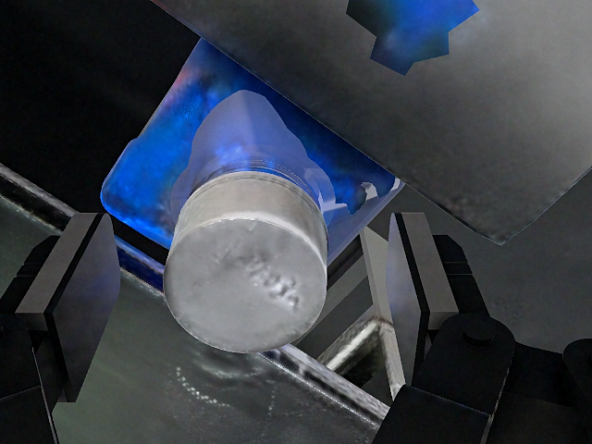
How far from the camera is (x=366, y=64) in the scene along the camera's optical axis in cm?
15.9

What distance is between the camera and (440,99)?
163mm

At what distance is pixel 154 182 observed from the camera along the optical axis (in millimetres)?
184

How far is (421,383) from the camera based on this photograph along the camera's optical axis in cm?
9.5

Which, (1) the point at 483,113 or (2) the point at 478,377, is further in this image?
(1) the point at 483,113

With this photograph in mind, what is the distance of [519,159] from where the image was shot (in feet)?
0.560

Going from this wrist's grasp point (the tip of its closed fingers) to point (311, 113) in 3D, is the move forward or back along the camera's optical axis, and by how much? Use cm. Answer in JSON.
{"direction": "forward", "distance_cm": 1.9}

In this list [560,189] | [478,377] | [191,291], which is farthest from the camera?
[560,189]

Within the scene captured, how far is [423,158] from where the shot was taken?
17.1cm

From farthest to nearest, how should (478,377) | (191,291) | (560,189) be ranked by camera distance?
(560,189) > (191,291) > (478,377)

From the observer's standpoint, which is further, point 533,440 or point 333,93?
point 333,93

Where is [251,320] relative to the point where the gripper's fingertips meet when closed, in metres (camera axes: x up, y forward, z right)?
(-0.018, 0.007, -0.001)

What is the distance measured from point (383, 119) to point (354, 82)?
13mm

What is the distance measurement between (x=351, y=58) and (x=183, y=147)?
5.3cm

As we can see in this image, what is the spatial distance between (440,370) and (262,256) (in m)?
0.058

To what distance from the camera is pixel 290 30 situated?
0.510 ft

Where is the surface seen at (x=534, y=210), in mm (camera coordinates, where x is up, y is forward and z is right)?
(3, 178, 66)

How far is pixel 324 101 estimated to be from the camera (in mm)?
164

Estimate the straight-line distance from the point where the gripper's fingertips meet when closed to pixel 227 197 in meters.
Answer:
0.014

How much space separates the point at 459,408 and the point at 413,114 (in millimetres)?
96

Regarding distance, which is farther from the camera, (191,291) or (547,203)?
(547,203)

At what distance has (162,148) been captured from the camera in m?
0.181

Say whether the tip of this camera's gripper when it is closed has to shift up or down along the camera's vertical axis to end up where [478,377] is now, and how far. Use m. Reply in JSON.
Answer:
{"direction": "down", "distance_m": 0.017}

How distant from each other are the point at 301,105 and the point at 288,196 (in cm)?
2.6

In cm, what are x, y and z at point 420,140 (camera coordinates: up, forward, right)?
(2.2, 16.9, 3.3)

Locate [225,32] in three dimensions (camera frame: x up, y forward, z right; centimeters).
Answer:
(4.6, 15.6, -1.7)

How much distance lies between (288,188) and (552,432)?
0.083 metres
